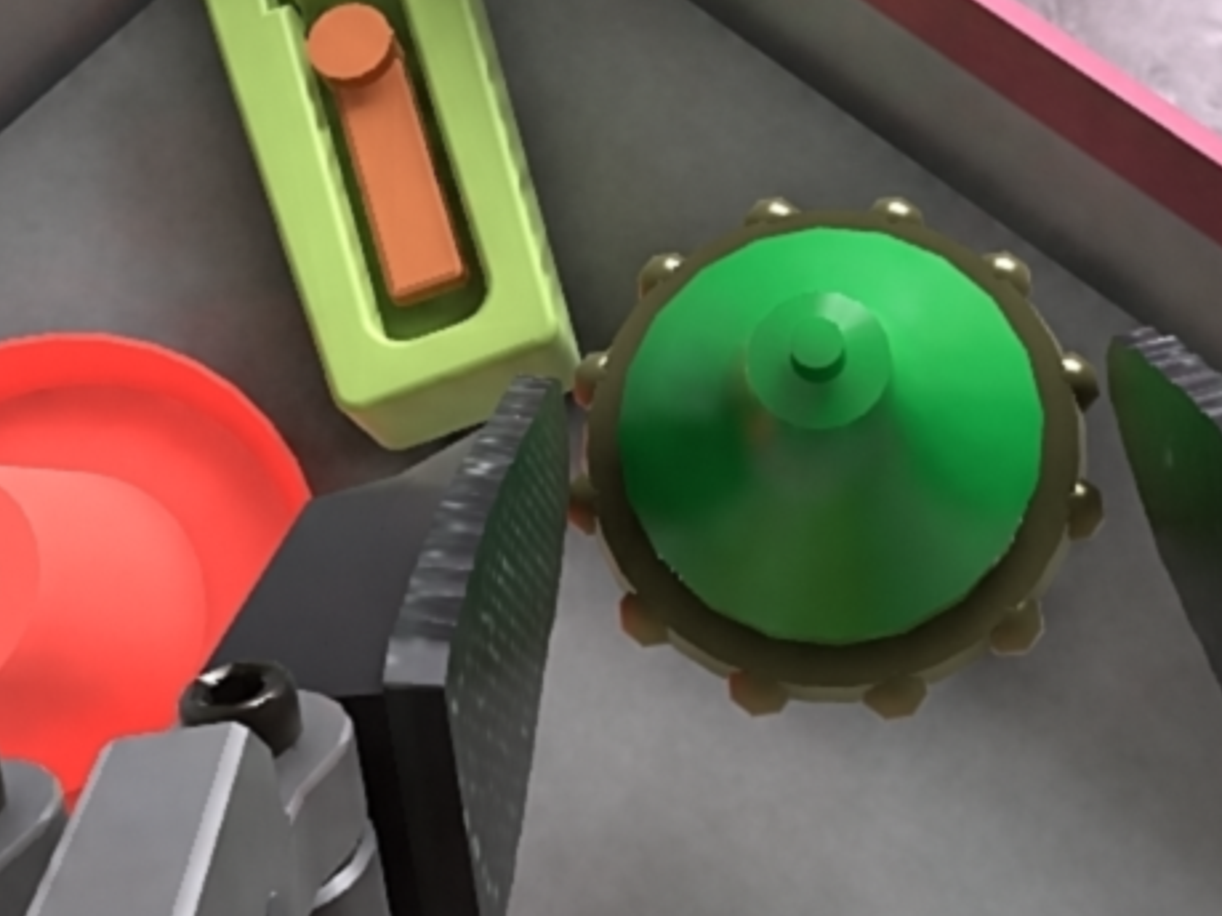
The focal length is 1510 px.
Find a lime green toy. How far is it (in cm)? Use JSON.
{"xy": [382, 99], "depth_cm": 17.5}
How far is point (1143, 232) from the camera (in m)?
0.166
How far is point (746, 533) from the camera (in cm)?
12.4
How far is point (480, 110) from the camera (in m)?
0.171
